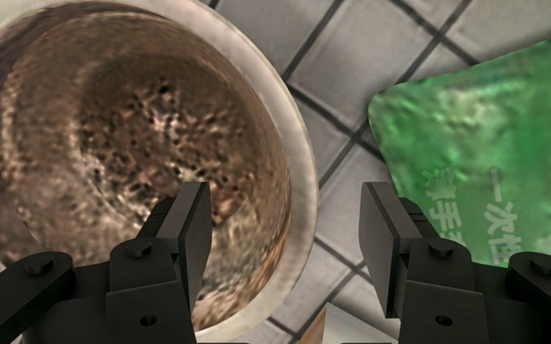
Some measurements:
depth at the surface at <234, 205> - 197mm
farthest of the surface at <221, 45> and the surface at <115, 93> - the surface at <115, 93>
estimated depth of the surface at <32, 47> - 161mm
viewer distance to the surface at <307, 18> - 174mm
